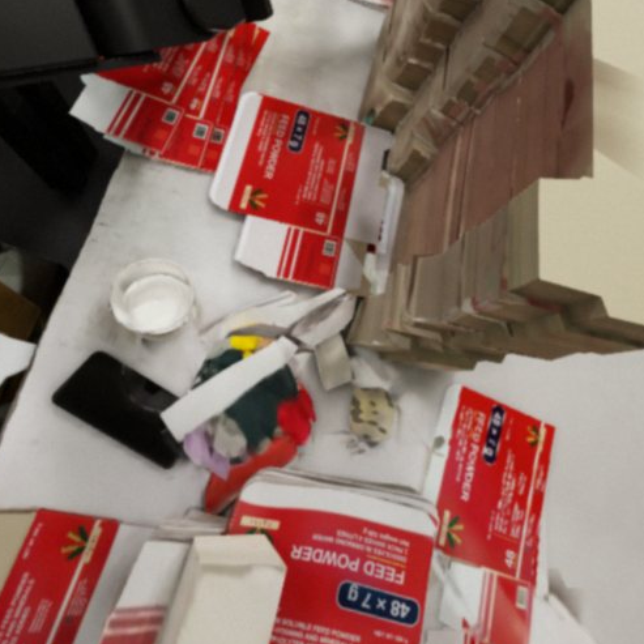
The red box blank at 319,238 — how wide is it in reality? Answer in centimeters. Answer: 25.9cm
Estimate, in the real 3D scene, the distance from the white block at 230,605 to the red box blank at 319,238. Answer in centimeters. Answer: 45.3cm
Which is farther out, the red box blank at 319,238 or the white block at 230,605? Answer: the red box blank
